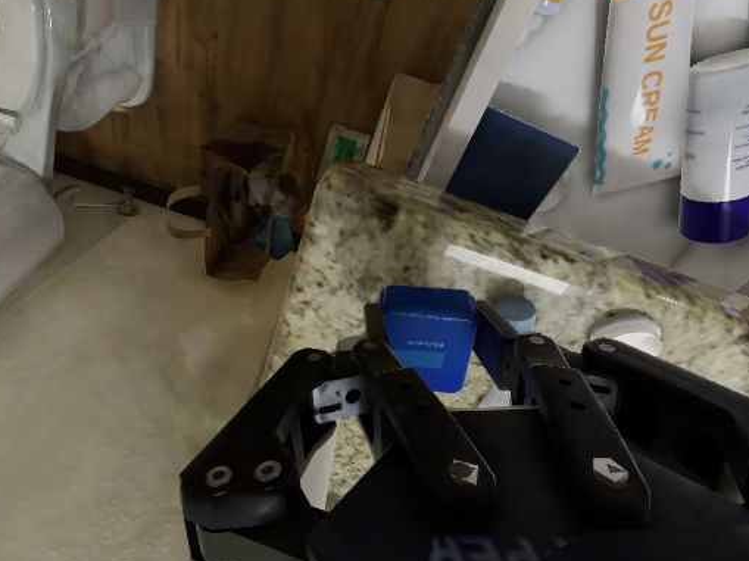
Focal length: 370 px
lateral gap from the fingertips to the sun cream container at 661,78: right: 14.9 cm
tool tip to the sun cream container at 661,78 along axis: 8.8 cm
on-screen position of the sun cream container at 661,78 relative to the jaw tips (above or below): above
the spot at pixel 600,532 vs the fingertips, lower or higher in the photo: lower
